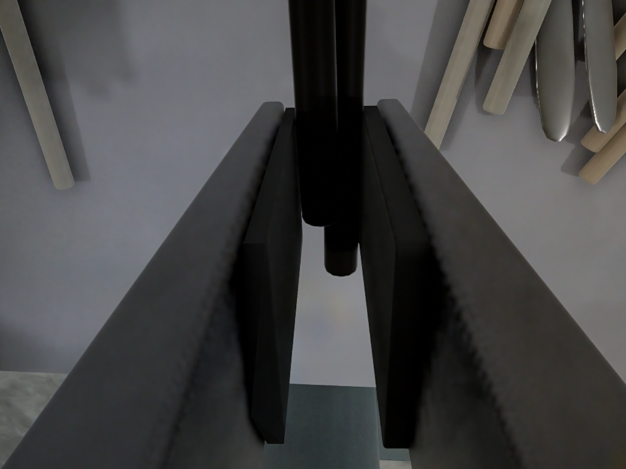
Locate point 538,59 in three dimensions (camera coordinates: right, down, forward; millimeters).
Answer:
(70, -54, 145)

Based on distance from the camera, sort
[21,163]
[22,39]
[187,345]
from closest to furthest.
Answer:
[187,345] < [22,39] < [21,163]

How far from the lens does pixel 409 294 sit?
0.04 metres

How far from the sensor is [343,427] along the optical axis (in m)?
0.58

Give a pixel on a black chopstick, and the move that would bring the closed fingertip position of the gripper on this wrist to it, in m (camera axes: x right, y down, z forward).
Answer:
(302, 14), offset (-0.005, -0.021, -0.024)

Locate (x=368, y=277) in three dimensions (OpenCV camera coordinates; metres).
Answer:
(0.009, 0.007, 0.074)

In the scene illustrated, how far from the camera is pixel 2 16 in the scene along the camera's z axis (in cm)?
15.0

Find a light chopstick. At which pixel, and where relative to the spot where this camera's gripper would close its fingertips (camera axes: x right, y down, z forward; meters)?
(14,43), offset (-0.102, -0.051, 0.061)

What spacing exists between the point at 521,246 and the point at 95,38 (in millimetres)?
181

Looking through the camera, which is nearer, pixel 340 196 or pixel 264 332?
pixel 264 332

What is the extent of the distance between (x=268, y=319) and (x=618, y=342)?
0.23 metres

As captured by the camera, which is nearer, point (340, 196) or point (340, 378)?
point (340, 196)

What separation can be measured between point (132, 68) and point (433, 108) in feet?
0.35

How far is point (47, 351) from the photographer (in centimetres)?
23.7

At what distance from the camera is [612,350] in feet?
0.73

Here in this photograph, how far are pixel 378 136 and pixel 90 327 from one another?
0.677 ft

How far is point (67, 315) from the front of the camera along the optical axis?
224 mm

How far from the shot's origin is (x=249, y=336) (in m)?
0.04

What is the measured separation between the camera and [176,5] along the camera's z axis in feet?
0.51
